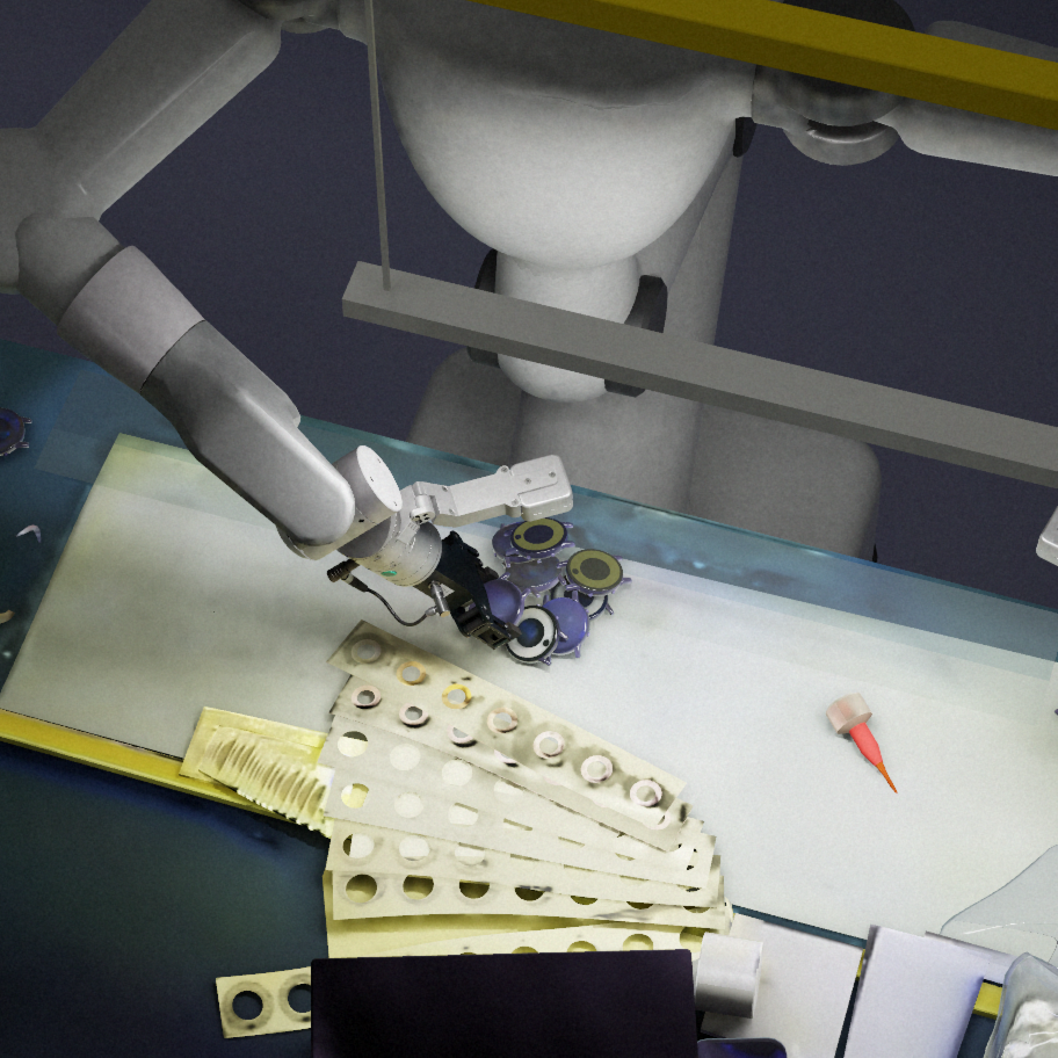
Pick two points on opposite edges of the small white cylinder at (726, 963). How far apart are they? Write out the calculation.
True size: about 6.0 cm
Endpoints: (719, 1013), (731, 936)
Apparent size = sqrt((731 - 719)^2 + (1013 - 936)^2) = 78 px
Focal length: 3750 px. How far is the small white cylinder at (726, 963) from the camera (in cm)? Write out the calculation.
Depth = focal length * true size / apparent size = 3750 * 6.0 / 78 = 288.5 cm
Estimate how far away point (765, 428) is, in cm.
380.2
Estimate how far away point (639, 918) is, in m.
2.955
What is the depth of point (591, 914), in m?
2.959
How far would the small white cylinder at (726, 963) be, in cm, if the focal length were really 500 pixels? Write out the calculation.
Depth = focal length * true size / apparent size = 500 * 6.0 / 78 = 38.5 cm
